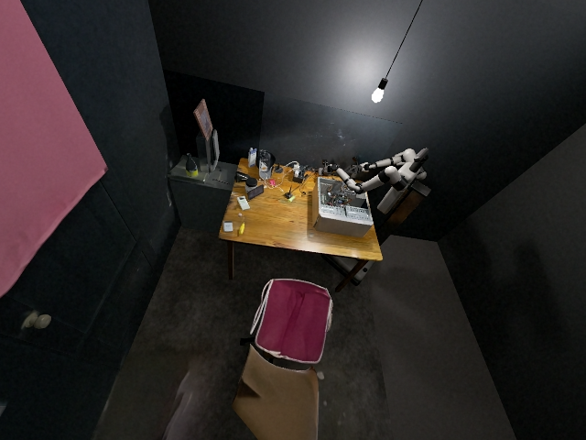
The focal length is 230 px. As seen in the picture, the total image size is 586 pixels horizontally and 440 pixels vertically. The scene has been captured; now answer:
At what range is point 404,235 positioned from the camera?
302.6 cm

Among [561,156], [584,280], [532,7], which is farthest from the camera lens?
[561,156]

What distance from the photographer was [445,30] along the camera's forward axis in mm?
1400

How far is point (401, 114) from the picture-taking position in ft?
5.915

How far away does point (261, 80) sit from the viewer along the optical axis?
5.449 feet

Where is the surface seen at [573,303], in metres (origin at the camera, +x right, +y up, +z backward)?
(2.059, -0.614, -1.700)

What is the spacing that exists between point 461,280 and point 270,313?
2335 millimetres

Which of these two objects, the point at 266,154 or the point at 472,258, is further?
the point at 472,258

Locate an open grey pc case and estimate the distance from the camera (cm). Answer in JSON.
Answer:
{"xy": [352, 214], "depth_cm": 177.0}

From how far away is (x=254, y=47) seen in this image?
1510 mm

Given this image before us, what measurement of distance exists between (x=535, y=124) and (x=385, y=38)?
1414 millimetres

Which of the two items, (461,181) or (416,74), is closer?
(416,74)

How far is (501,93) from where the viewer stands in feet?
5.433

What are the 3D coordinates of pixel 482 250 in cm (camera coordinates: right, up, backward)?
(200.6, -32.7, -246.4)

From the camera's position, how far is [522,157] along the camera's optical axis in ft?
6.721

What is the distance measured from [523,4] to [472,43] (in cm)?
25.1

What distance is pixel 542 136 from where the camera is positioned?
1888 mm

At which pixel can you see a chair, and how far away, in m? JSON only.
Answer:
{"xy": [276, 414], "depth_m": 0.980}

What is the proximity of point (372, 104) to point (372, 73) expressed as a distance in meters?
0.217
